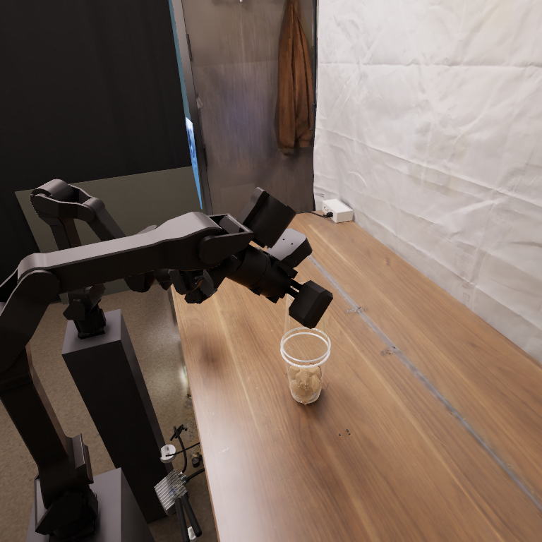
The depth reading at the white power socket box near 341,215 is 146.2 cm.
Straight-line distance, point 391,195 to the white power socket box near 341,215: 27.9 cm.
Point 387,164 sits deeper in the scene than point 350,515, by 60.7 cm.
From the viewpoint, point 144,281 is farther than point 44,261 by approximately 45.0 cm.
